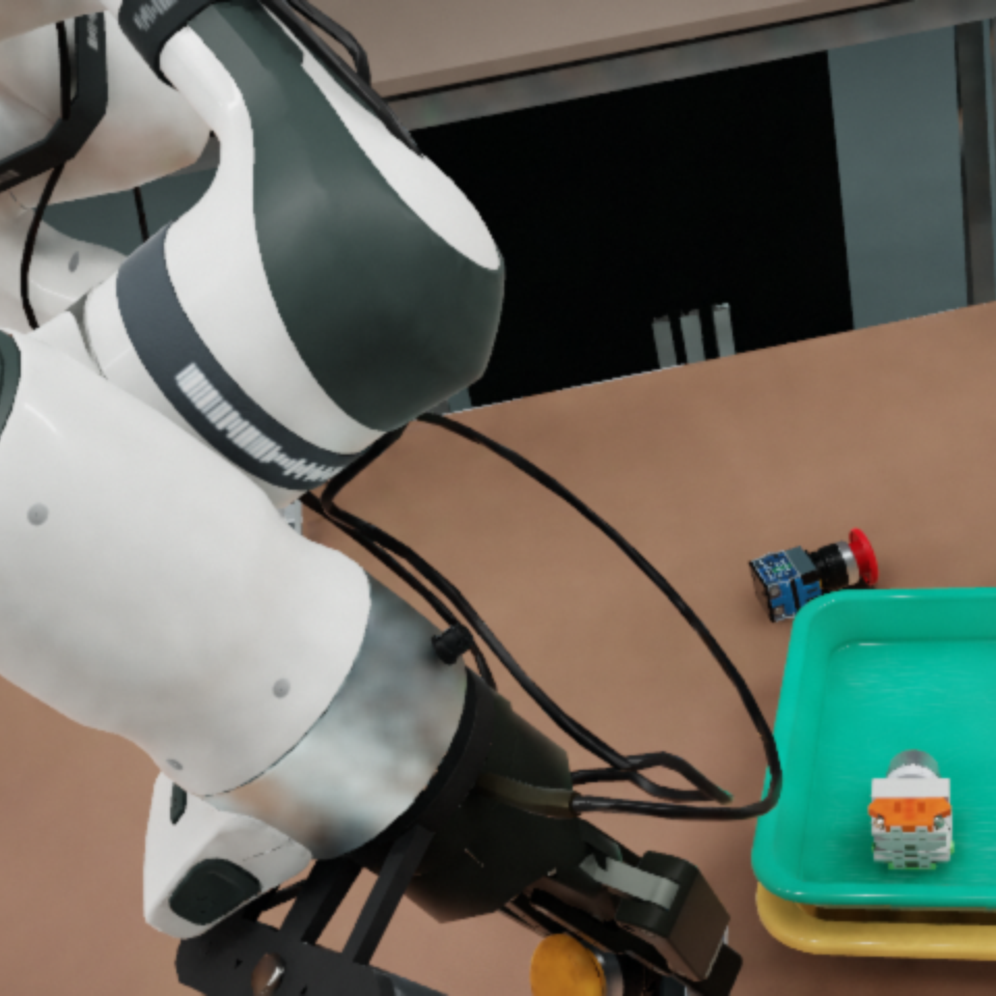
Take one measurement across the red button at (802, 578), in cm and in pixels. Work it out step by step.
True size ≈ 8.1 cm
Edge pixels: (755, 592), (875, 558)
Size in the image = √((875 − 755)² + (592 − 558)²) = 125 px
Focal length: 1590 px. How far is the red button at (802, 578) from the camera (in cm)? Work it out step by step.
Distance = focal length × true size / size in the image = 1590 × 8.1 / 125 = 103.0 cm
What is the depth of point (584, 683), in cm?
100.2
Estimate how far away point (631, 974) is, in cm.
59.9
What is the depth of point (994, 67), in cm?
178.2
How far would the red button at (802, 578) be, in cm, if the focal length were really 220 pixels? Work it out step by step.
Distance = focal length × true size / size in the image = 220 × 8.1 / 125 = 14.3 cm
